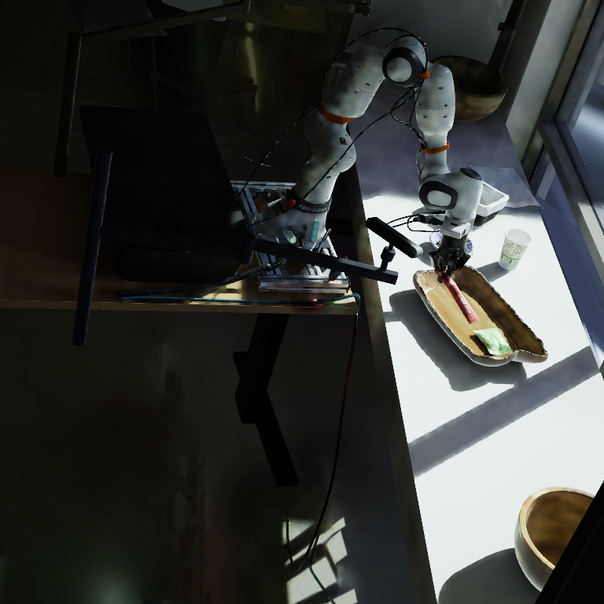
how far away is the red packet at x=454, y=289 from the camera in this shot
About 3.52 metres

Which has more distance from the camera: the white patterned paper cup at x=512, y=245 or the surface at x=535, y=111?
The surface at x=535, y=111

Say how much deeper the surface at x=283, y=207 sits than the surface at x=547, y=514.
About 0.67 metres

